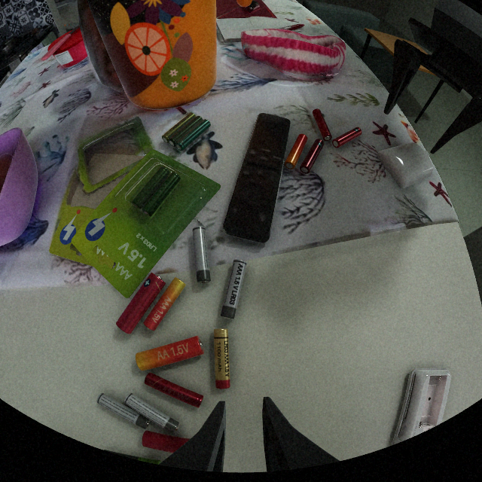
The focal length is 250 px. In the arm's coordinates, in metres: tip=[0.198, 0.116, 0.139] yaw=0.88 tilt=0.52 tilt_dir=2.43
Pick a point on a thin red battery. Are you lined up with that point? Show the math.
Thin red battery: at (168, 386)
Spot straight below the gripper: (242, 386)
Error right in the picture ~ -0.051 m
Error up in the picture ~ -0.001 m
Picture right, in the arm's axes = (cos(yaw), sin(yaw)) = (cos(0.88), sin(0.88)) = (0.637, 0.771)
Picture up, in the arm's axes = (-sin(yaw), cos(yaw)) = (-0.771, 0.637)
Move = error right * picture right + error up * picture up = -0.051 * (0.637, 0.771) + (-0.001) * (-0.771, 0.637) = (-0.032, -0.040) m
Target = tip + move = (0.198, 0.116) + (-0.032, -0.040) = (0.166, 0.076) m
Distance to move = sqrt((-0.032)**2 + (-0.040)**2) = 0.051 m
Lined up (within 0.02 m)? 0.051 >= 0.02, so no
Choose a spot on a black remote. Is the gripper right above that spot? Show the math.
Black remote: at (254, 224)
Spot straight below the gripper: (242, 386)
Error right in the picture ~ 0.009 m
Error up in the picture ~ 0.122 m
Picture right, in the arm's axes = (cos(yaw), sin(yaw)) = (cos(0.88), sin(0.88)) = (0.637, 0.771)
Picture up, in the arm's axes = (-sin(yaw), cos(yaw)) = (-0.771, 0.637)
Move = error right * picture right + error up * picture up = 0.009 * (0.637, 0.771) + 0.122 * (-0.771, 0.637) = (-0.088, 0.085) m
Target = tip + move = (0.198, 0.116) + (-0.088, 0.085) = (0.110, 0.201) m
Distance to move = sqrt((-0.088)**2 + 0.085**2) = 0.122 m
Lined up (within 0.02 m)? 0.122 >= 0.02, so no
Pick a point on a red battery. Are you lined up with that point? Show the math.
Red battery: at (323, 124)
Spot straight below the gripper: (242, 386)
Error right in the picture ~ 0.087 m
Error up in the picture ~ 0.239 m
Picture right, in the arm's axes = (cos(yaw), sin(yaw)) = (cos(0.88), sin(0.88)) = (0.637, 0.771)
Picture up, in the arm's axes = (-sin(yaw), cos(yaw)) = (-0.771, 0.637)
Move = error right * picture right + error up * picture up = 0.087 * (0.637, 0.771) + 0.239 * (-0.771, 0.637) = (-0.129, 0.219) m
Target = tip + move = (0.198, 0.116) + (-0.129, 0.219) = (0.069, 0.335) m
Distance to move = sqrt((-0.129)**2 + 0.219**2) = 0.254 m
Lined up (within 0.02 m)? 0.254 >= 0.02, so no
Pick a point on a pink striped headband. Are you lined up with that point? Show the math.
Pink striped headband: at (296, 60)
Spot straight below the gripper: (242, 386)
Error right in the picture ~ 0.072 m
Error up in the picture ~ 0.350 m
Picture right, in the arm's axes = (cos(yaw), sin(yaw)) = (cos(0.88), sin(0.88)) = (0.637, 0.771)
Picture up, in the arm's axes = (-sin(yaw), cos(yaw)) = (-0.771, 0.637)
Move = error right * picture right + error up * picture up = 0.072 * (0.637, 0.771) + 0.350 * (-0.771, 0.637) = (-0.224, 0.278) m
Target = tip + move = (0.198, 0.116) + (-0.224, 0.278) = (-0.026, 0.394) m
Distance to move = sqrt((-0.224)**2 + 0.278**2) = 0.357 m
Lined up (within 0.02 m)? 0.357 >= 0.02, so no
